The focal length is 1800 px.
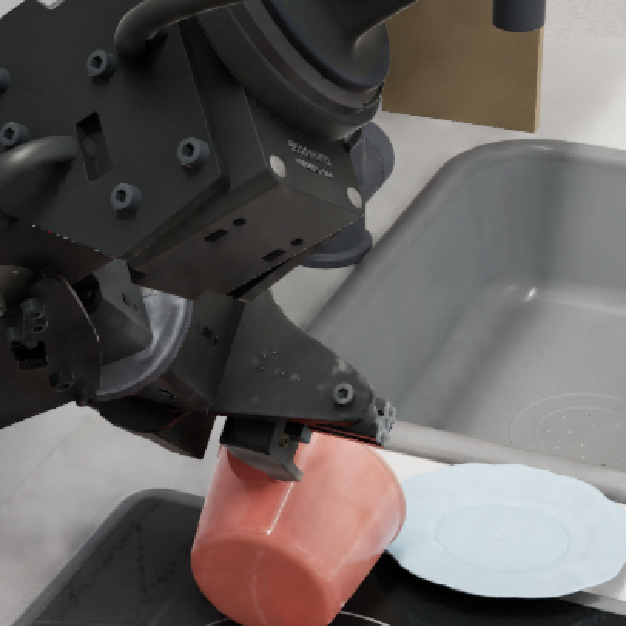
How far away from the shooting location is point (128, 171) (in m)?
0.29

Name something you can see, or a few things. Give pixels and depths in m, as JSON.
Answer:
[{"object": "light blue plate", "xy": [495, 518], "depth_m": 0.557}]

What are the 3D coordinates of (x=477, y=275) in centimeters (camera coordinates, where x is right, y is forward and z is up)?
(7.1, 78.9, 1.6)

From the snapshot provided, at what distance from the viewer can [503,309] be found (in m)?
0.80

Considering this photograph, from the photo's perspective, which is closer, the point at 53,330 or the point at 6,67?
the point at 6,67

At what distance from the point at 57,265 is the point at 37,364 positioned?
3.5 cm

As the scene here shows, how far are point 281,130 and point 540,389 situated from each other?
0.47 meters

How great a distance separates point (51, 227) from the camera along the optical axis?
293mm

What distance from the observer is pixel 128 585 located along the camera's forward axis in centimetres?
53.1

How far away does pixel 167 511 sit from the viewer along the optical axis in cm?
56.3

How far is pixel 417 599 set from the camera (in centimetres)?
52.4

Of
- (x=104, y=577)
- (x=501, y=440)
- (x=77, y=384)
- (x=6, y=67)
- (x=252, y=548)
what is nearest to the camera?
(x=6, y=67)

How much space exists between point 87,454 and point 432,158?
259 millimetres

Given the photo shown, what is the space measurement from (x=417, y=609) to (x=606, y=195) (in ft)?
1.02

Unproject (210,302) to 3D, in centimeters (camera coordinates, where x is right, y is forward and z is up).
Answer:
(-2.3, 40.5, 0.2)

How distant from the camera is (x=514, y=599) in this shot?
52.3cm

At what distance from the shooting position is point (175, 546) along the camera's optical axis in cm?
54.7

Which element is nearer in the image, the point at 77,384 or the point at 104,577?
the point at 77,384
